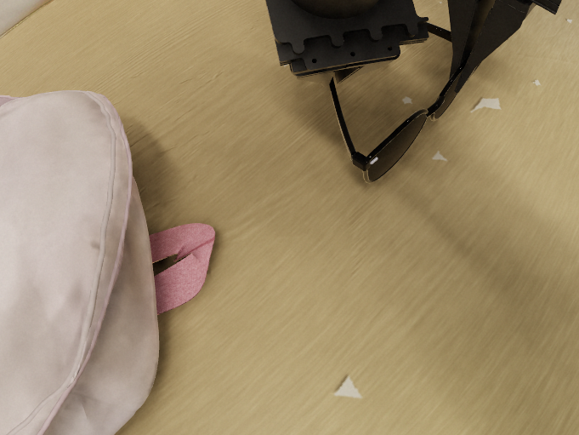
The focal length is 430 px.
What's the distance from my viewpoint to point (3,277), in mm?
186
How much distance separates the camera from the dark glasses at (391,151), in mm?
258
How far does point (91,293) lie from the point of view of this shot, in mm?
170
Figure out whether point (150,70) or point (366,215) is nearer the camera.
point (366,215)
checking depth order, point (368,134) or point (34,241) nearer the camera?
point (34,241)
